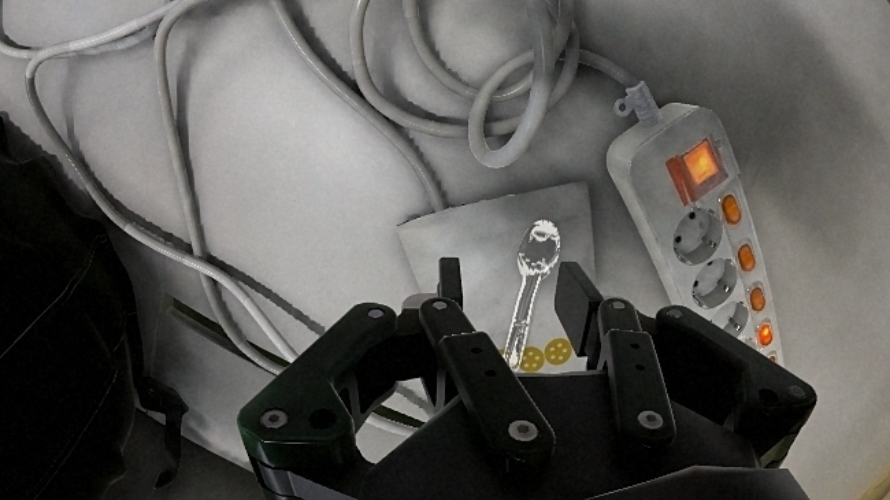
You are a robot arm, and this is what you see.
<question>Horizontal alignment with the white power cable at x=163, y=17 requires moving which way, left or right?
A) left B) right</question>
<answer>A) left</answer>
<question>please estimate depth for the white power cable
A) 0.319 m B) 0.199 m</question>
<answer>B) 0.199 m</answer>
<question>gripper has to go left to reach the point at x=441, y=55?
A) No B) Yes</question>
<answer>B) Yes</answer>
<question>The clear plastic spoon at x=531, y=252 left of the gripper?
A) Yes B) No</question>
<answer>B) No</answer>
<question>Still short of the white power strip at x=677, y=188 after the jaws advance 0.1 m straight ahead?
A) No B) Yes</question>
<answer>A) No</answer>
<question>In the gripper's own coordinates, how far up or down is the white power strip at x=677, y=188 from its approach axis?
A) down 0.023 m B) up 0.023 m</question>
<answer>B) up 0.023 m</answer>
<question>How big a vertical shift, in the end effector's frame, aims the gripper at the white power cable?
A) up 0.128 m B) down 0.128 m</question>
<answer>A) up 0.128 m</answer>
<question>Quick one: is the white power strip at x=677, y=188 leftward of the tool tip?
A) No B) Yes</question>
<answer>A) No</answer>
